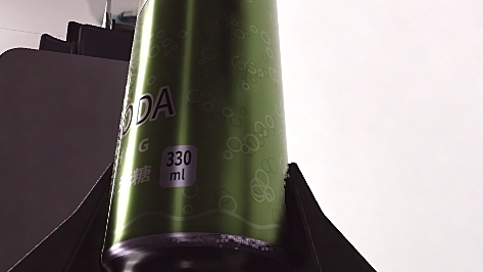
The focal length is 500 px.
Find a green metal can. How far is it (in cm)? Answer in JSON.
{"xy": [189, 208], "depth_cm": 12.9}
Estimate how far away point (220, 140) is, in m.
0.142
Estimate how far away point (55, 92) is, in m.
0.721
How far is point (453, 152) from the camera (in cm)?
32.2
